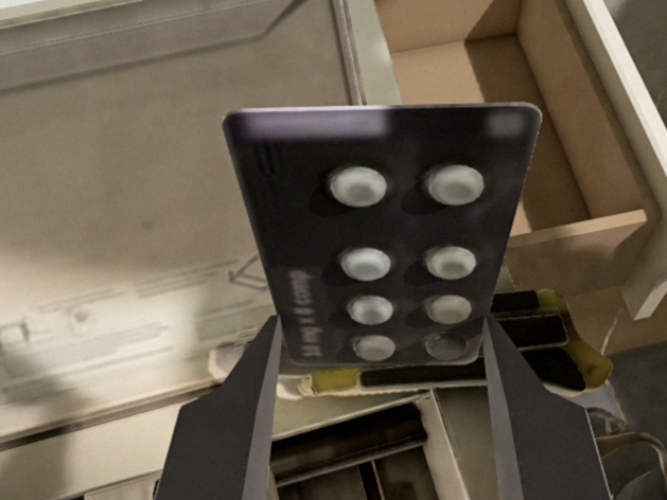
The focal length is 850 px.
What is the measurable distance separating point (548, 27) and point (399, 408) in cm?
44.1

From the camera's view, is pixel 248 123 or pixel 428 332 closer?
pixel 248 123

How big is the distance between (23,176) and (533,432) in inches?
10.46

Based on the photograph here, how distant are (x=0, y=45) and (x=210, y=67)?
3.06 inches

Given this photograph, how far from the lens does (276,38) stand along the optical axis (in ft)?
1.101

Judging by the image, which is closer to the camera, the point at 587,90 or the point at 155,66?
the point at 155,66

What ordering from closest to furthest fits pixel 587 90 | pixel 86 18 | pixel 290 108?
pixel 290 108, pixel 86 18, pixel 587 90

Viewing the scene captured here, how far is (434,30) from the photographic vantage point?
806mm

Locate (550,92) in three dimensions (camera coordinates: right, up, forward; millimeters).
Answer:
(201, 146, 766)

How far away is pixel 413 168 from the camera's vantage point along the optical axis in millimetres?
129

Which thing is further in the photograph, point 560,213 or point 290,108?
point 560,213

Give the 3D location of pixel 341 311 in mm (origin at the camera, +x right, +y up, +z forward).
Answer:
(2, -12, 169)

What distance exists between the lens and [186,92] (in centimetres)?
33.8

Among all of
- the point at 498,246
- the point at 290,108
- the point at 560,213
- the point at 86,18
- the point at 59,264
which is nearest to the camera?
the point at 290,108

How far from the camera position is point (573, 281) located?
2.231ft

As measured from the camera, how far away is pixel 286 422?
369 millimetres

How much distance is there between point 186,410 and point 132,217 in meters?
0.226

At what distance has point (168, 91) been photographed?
33.7cm

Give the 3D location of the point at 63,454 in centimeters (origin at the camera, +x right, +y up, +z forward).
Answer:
(-11.2, -8.5, 36.9)

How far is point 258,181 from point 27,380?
0.277m

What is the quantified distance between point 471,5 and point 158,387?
1.775 feet

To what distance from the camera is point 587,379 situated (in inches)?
13.62

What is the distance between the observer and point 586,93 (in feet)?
2.226
